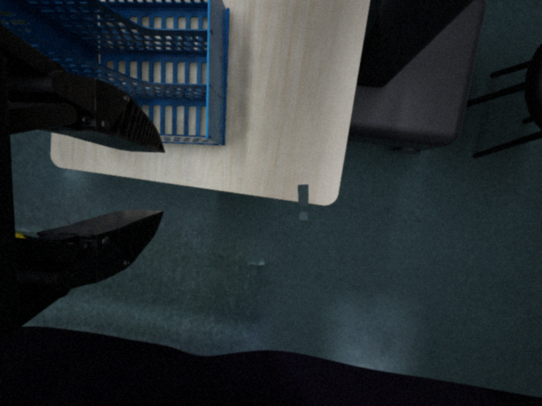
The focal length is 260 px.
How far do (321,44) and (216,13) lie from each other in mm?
194

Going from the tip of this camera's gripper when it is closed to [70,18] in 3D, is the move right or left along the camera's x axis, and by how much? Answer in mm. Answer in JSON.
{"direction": "left", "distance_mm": 219}

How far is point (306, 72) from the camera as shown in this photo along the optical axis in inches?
19.22

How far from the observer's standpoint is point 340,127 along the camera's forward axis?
493 millimetres

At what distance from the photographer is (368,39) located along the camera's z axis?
59.5 cm

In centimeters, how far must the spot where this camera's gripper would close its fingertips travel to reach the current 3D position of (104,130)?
6.4

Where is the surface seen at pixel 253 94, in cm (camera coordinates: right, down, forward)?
(-3.5, -21.1, 49.8)

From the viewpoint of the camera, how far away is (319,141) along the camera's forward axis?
1.635 ft

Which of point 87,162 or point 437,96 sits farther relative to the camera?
point 437,96

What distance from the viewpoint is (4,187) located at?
6.4cm

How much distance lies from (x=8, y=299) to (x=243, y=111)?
0.482 metres

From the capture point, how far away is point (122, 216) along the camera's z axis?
15.2 cm

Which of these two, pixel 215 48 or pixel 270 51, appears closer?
pixel 215 48

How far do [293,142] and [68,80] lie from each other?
0.430 meters

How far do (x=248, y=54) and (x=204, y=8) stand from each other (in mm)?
113

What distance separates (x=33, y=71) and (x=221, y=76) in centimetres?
43.1

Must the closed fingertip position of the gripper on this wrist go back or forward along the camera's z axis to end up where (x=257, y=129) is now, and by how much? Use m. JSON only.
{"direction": "forward", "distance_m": 0.328}

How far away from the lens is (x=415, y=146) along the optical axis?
3.029ft

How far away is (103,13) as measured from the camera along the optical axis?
372 mm

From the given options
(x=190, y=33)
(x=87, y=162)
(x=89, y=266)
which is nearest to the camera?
(x=89, y=266)

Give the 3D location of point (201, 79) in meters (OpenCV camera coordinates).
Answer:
(-0.135, -0.240, 0.498)

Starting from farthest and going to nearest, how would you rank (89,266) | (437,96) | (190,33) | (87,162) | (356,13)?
1. (437,96)
2. (87,162)
3. (356,13)
4. (190,33)
5. (89,266)

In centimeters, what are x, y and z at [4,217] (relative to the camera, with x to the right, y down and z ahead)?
(-6.7, 0.4, 6.5)

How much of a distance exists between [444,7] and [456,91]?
1.525 ft

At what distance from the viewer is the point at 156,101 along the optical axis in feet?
1.662

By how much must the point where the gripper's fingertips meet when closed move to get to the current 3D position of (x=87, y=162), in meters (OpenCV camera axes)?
(-0.296, -0.069, 0.358)
